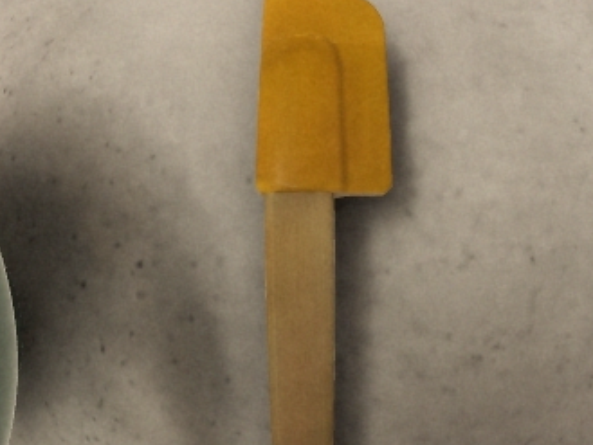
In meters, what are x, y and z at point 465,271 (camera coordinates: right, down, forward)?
(0.054, 0.015, 0.117)

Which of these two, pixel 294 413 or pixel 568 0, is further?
pixel 568 0

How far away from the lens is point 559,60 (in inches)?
5.03

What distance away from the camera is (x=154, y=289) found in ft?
0.393

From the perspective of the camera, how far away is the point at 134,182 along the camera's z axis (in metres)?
0.125

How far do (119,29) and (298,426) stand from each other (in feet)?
0.505

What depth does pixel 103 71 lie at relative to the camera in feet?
0.436

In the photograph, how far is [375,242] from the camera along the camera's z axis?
0.119 meters

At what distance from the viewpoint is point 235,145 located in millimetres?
126

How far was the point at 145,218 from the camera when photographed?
0.123 metres

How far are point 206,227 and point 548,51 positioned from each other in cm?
14.9

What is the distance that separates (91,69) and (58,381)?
0.117 meters

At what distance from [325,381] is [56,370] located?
99 mm

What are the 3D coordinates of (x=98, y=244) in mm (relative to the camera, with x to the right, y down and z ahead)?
(-67, 6, 123)

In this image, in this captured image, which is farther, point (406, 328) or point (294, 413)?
point (406, 328)

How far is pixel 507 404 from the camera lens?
110 mm

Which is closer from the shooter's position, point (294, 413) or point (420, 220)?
point (294, 413)
